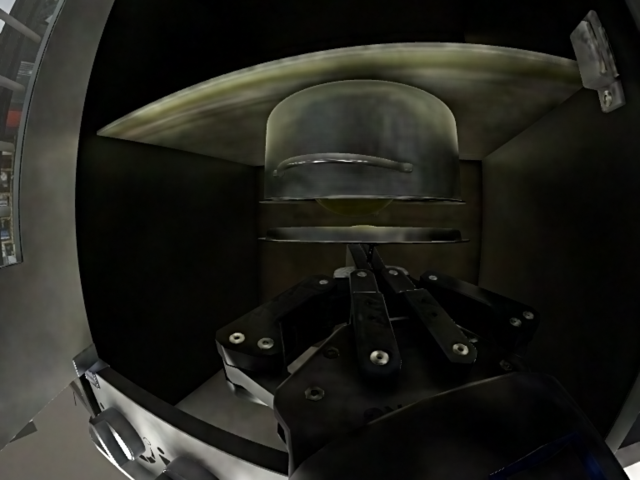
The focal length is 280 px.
the round silver metal disc at x=367, y=232 range from camera (m): 0.10
depth reading for the grey pot at x=322, y=157 (m): 0.09
camera depth of the spot at pixel x=530, y=280 (m): 0.15
the spot at pixel x=285, y=108/the spot at pixel x=342, y=224 closer to camera: spot at pixel x=285, y=108
the spot at pixel x=154, y=320 depth (m): 0.21
depth to the spot at pixel x=372, y=84 (m): 0.10
proximity winner the spot at pixel x=198, y=297 vs the spot at pixel x=434, y=117: spot at pixel x=434, y=117
